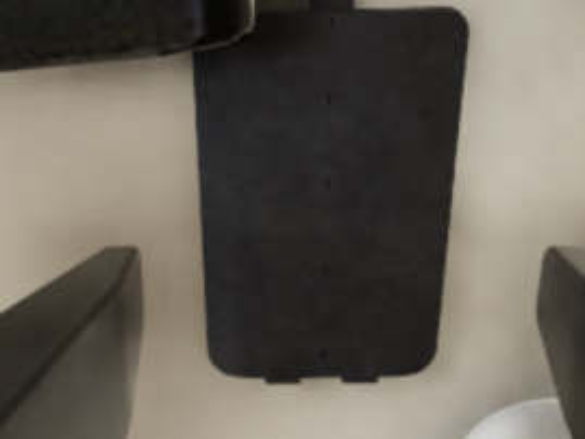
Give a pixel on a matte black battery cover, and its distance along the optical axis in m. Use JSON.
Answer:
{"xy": [353, 192], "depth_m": 0.122}

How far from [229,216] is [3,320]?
0.046 m

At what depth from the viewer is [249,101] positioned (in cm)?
11.5

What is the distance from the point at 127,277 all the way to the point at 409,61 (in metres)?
0.045

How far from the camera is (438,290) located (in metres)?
0.132

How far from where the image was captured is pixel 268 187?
12.1 centimetres

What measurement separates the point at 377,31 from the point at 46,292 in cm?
5.1

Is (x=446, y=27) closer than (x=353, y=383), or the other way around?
(x=446, y=27)

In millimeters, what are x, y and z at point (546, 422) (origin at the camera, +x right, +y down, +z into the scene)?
(37, 30, 133)

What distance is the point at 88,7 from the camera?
0.088m

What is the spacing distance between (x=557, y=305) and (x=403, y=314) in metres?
0.031

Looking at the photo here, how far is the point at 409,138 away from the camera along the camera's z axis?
118 millimetres

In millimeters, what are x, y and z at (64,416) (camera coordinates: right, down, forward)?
(-20, 17, 78)

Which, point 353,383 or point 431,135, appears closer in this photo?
point 431,135

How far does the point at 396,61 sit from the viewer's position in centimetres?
11.2

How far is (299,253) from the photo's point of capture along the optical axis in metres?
0.126

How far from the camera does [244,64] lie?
0.112m
